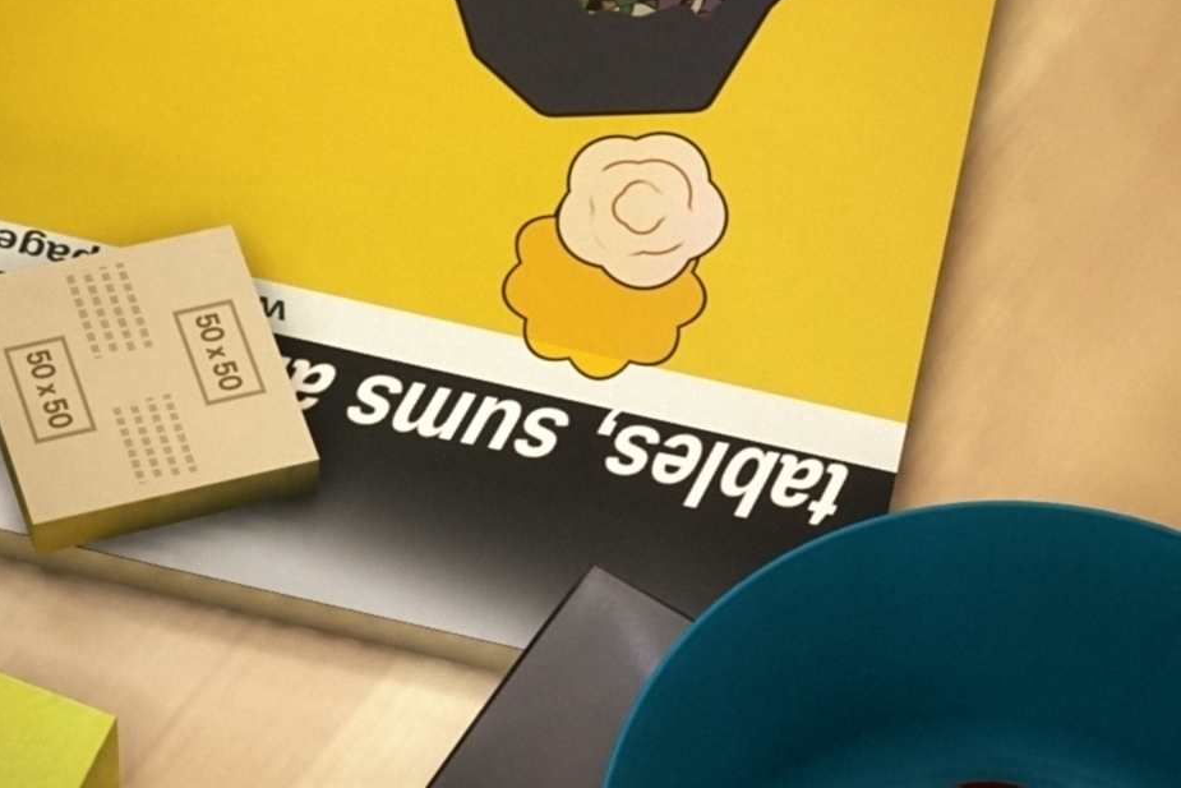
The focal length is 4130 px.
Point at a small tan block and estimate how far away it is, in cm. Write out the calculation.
Pixel: (164, 353)
Edge pixels: (105, 251), (170, 524)
Apparent span = sqrt((170 - 105)^2 + (524 - 251)^2) = 281 px
True span ≈ 5.1 cm
Distance from the camera = focal length * true span / apparent span = 4130 * 5.1 / 281 = 75.0 cm
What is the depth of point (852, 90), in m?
0.769
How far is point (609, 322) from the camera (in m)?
0.734
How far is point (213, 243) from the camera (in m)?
0.722
